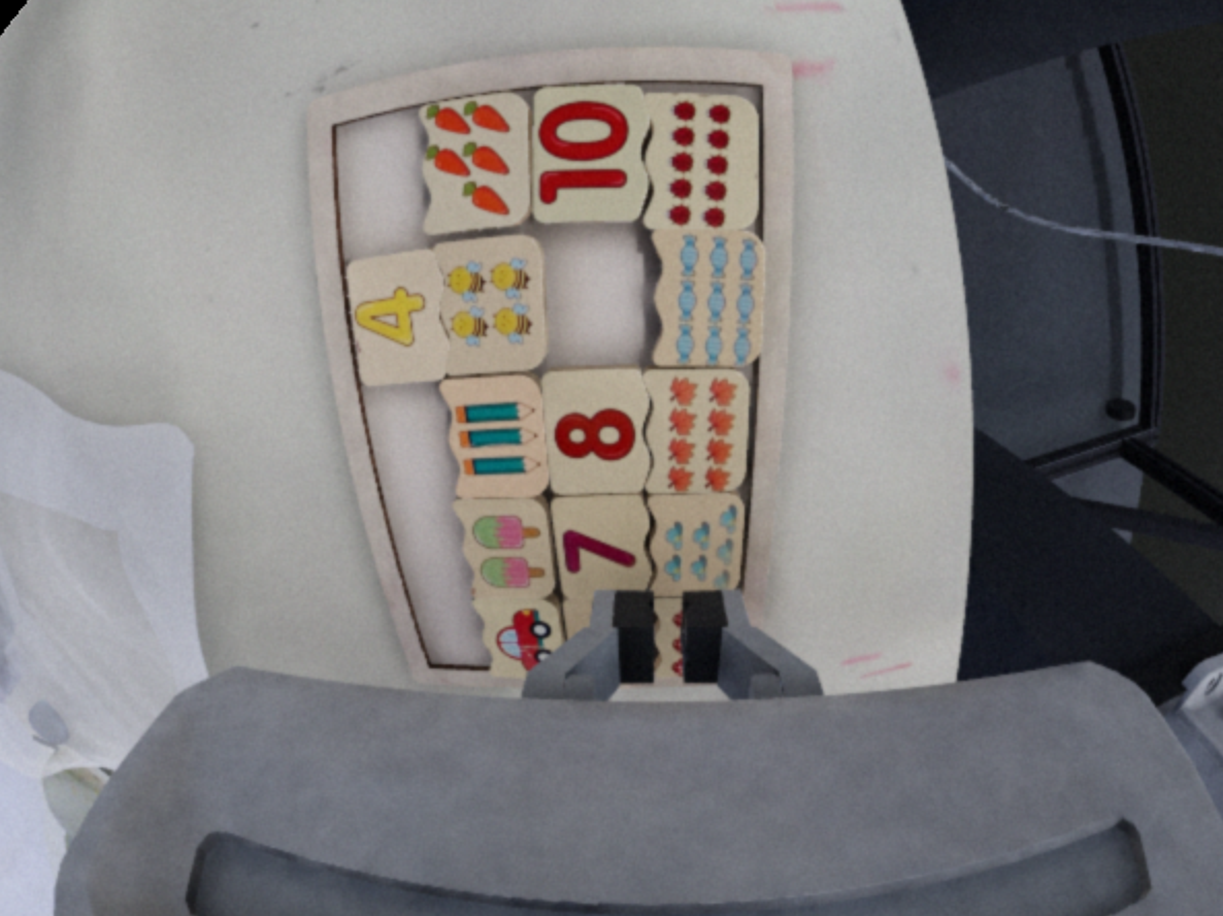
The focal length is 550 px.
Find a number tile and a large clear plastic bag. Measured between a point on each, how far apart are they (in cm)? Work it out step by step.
Number tile: pixel (586, 553), depth ≈ 16.4 cm
Large clear plastic bag: pixel (87, 527), depth ≈ 13.8 cm
Offset across the image ≈ 20.4 cm
Depth offset = 16.4 - 13.8 = 2.6 cm
Total distance = √(offset across the image² + depth offset²) = √(20.4² + 2.6²) = 20.6 cm
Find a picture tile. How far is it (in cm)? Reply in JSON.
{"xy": [485, 329], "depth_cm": 13.3}
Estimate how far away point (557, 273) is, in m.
0.133
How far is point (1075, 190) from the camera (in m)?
0.724
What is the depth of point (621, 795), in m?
0.071
